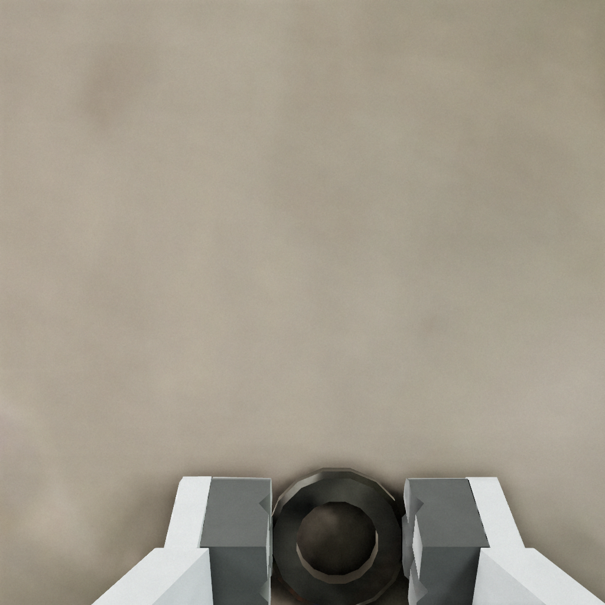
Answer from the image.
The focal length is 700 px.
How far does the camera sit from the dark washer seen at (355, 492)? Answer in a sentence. From where the picture was taken, the dark washer seen at (355, 492) is about 11.9 cm away.
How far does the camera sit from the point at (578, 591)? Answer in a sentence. From where the picture was taken, the point at (578, 591) is about 9.1 cm away.
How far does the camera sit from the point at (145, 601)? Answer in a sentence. From where the picture was taken, the point at (145, 601) is about 8.9 cm away.
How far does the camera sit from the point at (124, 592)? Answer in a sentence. From where the picture was taken, the point at (124, 592) is about 9.1 cm away.
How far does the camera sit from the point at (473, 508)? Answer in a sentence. From where the picture was taken, the point at (473, 508) is about 10.6 cm away.
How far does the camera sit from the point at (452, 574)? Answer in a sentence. From where the picture was taken, the point at (452, 574) is about 10.1 cm away.
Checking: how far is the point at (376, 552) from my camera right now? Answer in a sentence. The point at (376, 552) lies at roughly 11.9 cm from the camera.
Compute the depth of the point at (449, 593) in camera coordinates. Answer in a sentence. In camera coordinates, the point at (449, 593) has a depth of 10.3 cm.
